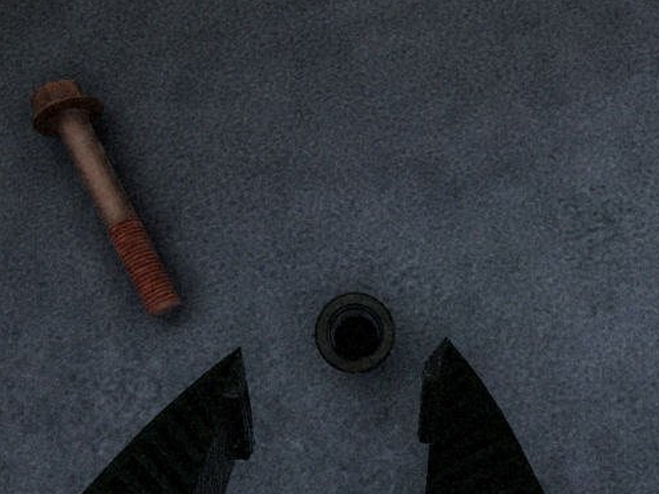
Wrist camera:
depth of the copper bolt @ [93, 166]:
16cm
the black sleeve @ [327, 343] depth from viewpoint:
12cm
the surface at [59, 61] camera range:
18cm
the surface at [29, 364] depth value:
16cm
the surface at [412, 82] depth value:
17cm
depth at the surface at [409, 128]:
17cm
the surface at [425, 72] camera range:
17cm
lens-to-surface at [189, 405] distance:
10cm
